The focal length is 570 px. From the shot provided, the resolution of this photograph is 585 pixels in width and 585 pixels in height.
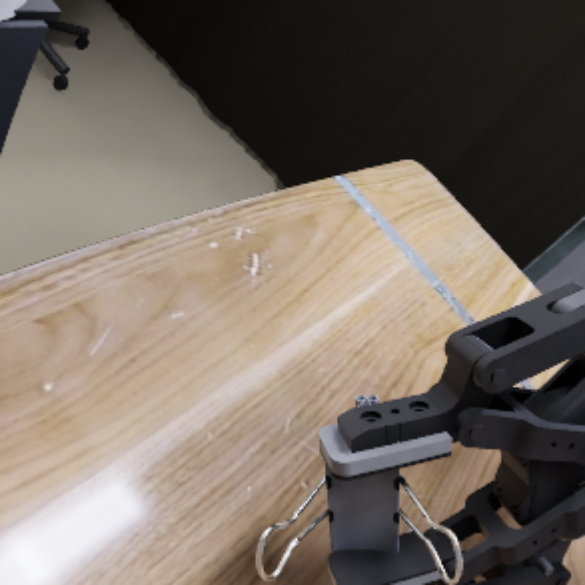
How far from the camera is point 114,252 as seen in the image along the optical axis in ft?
1.03

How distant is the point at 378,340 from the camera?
406 millimetres

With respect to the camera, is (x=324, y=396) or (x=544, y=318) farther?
(x=324, y=396)

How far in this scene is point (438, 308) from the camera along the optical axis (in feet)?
1.60

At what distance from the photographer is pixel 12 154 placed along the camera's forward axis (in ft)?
5.02

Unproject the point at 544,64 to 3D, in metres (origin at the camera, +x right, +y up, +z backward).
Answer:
(0.772, 0.726, -1.578)

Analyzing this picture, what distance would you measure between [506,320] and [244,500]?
0.501 feet

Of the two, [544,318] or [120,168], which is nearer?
[544,318]

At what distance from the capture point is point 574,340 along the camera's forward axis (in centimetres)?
16.4

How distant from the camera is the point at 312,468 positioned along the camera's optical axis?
0.30 metres

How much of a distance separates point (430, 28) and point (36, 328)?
1.83 metres

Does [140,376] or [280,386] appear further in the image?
[280,386]

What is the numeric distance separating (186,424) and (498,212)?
1.76 meters

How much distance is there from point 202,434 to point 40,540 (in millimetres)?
99

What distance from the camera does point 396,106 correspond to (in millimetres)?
1908

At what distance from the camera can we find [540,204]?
175.1cm

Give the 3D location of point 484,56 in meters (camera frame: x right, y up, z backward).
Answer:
(0.611, 0.781, -1.696)

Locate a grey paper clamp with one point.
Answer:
(366, 504)
